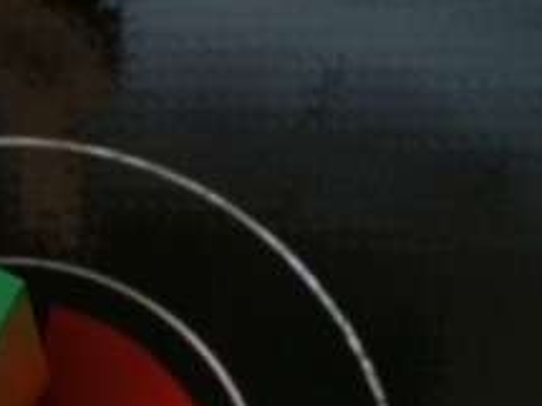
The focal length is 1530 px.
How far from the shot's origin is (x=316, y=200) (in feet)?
0.595

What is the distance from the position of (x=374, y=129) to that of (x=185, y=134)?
2.3 cm

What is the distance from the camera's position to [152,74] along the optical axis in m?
0.185

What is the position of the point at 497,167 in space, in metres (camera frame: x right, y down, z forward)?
(0.027, -0.004, 0.185)

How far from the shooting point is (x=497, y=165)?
185mm

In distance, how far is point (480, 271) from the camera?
0.180m

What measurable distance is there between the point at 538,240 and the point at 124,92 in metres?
0.052

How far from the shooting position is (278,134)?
0.184m

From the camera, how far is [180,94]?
185mm

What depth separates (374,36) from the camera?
0.189 m

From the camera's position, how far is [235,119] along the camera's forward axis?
0.184m

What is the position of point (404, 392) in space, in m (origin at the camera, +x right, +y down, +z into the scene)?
(0.015, 0.021, 0.175)

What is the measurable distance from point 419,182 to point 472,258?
1.1 centimetres

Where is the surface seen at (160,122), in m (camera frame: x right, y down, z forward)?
(-0.013, -0.010, 0.183)

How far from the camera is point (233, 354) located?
6.87 inches
